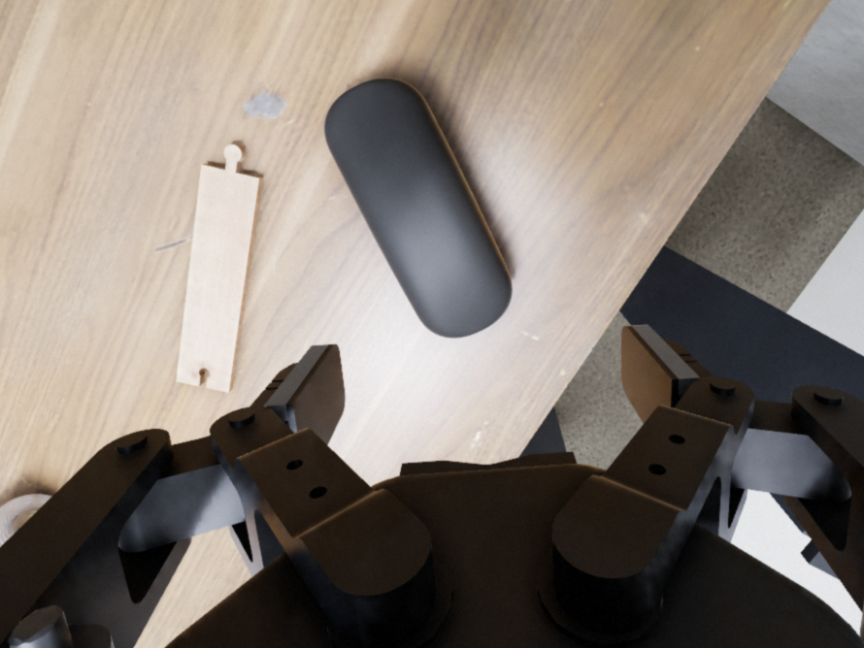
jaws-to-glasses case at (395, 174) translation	left 4.5 centimetres, up 5.0 centimetres, forward 13.0 centimetres
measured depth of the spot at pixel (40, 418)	34.2 centimetres
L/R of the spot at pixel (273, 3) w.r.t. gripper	left
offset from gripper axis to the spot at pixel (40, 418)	left 30.9 centimetres, down 12.4 centimetres
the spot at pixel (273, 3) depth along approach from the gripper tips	17.2 centimetres
